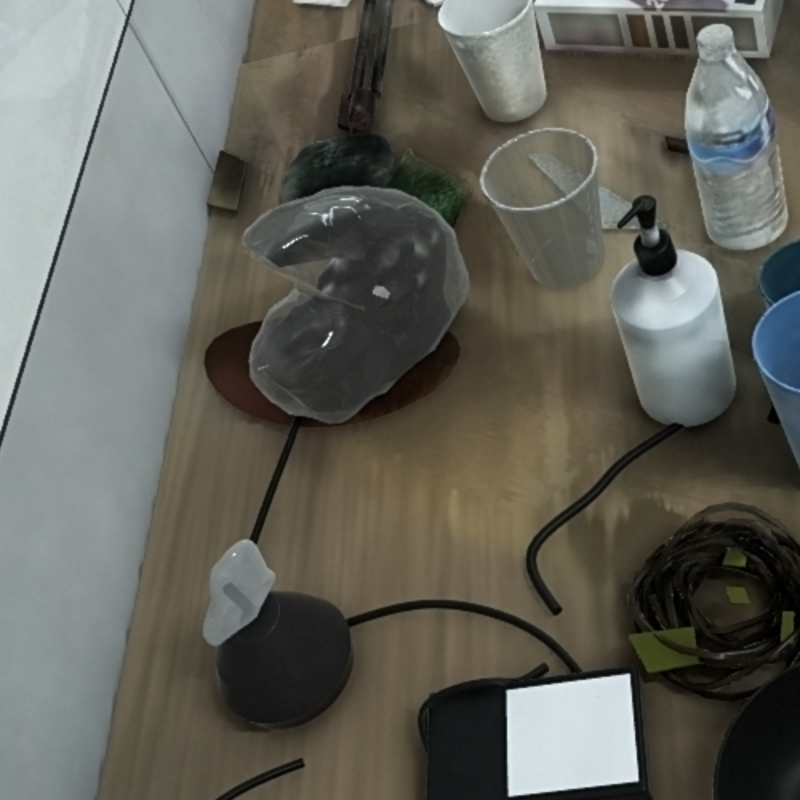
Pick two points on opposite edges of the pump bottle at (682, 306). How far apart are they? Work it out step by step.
True span: about 7.3 cm
Endpoints: (616, 320), (721, 299)
Span in the image = sqrt((721 - 616)^2 + (320 - 299)^2) = 107 px
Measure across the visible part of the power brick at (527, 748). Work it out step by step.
True span: about 13.9 cm
Endpoints: (427, 760), (647, 735)
Span in the image = sqrt((647 - 427)^2 + (760 - 735)^2) = 221 px
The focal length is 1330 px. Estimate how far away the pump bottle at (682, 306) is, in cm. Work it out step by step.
Depth = focal length * true span / span in the image = 1330 * 7.3 / 107 = 90.7 cm
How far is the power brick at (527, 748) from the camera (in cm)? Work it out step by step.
Depth = focal length * true span / span in the image = 1330 * 13.9 / 221 = 83.7 cm
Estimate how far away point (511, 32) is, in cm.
118.4
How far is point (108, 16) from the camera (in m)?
1.167
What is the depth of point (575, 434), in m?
1.004
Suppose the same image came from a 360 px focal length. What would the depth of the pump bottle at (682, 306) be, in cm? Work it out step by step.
Depth = focal length * true span / span in the image = 360 * 7.3 / 107 = 24.6 cm
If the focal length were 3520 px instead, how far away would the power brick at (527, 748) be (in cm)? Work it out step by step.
Depth = focal length * true span / span in the image = 3520 * 13.9 / 221 = 221.4 cm
